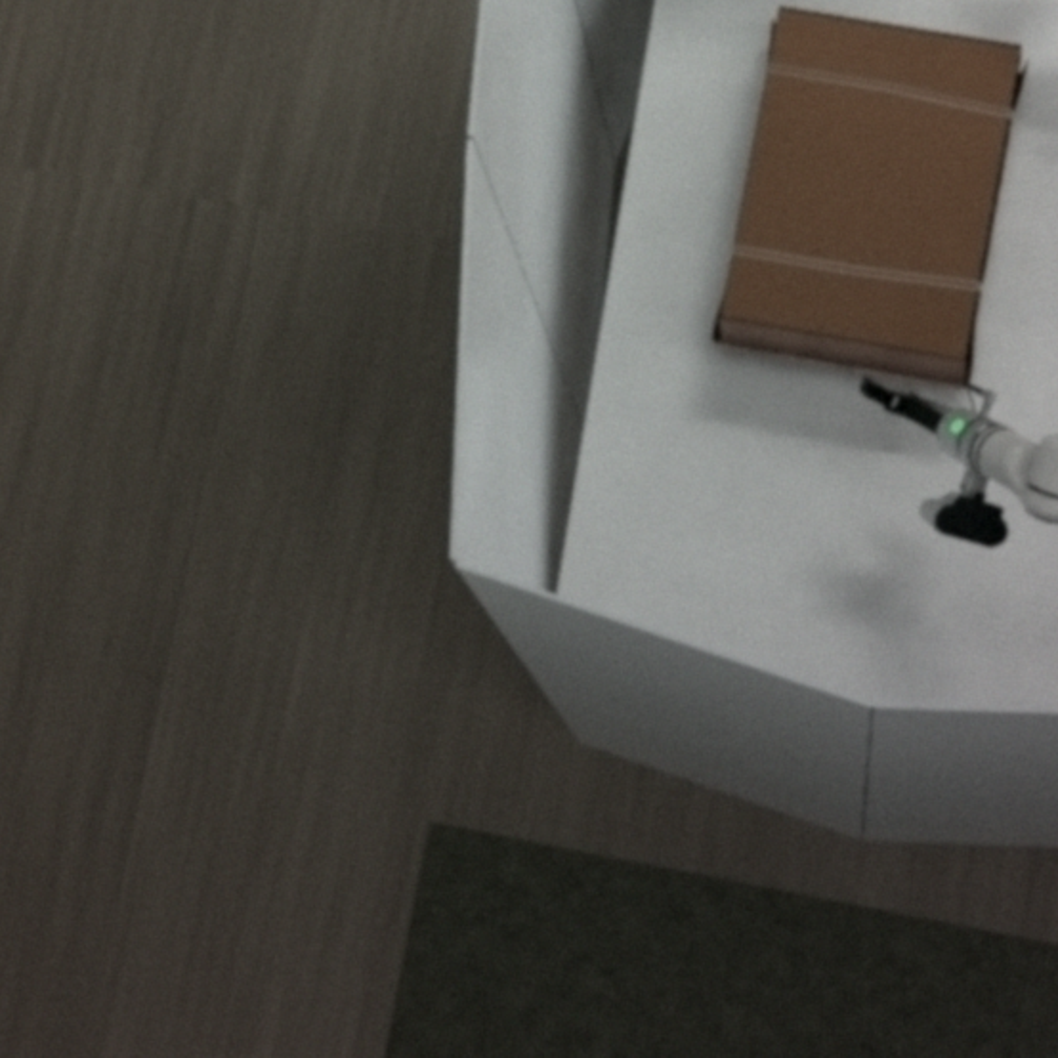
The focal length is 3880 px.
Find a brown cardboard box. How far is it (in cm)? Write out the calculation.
Pixel: (845, 123)
Edges: (839, 368), (901, 24)
Apparent size = sqrt((901 - 839)^2 + (368 - 24)^2) = 350 px
Real size: about 40.6 cm
Depth = focal length * real size / apparent size = 3880 * 40.6 / 350 = 450.1 cm
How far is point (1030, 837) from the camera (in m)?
4.995
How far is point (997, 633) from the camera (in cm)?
448.5
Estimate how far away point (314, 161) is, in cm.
548.1
